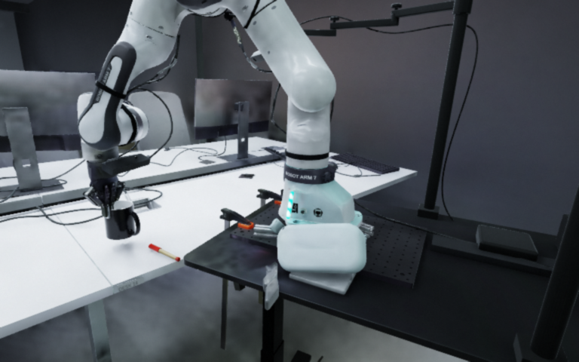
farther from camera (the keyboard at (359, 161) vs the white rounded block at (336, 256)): keyboard
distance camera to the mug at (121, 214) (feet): 3.2
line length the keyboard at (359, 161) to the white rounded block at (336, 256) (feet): 5.2
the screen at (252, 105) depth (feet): 7.2
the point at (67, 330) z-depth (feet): 5.6
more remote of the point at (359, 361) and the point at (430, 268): point at (359, 361)
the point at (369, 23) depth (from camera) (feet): 3.6
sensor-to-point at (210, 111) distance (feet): 6.5
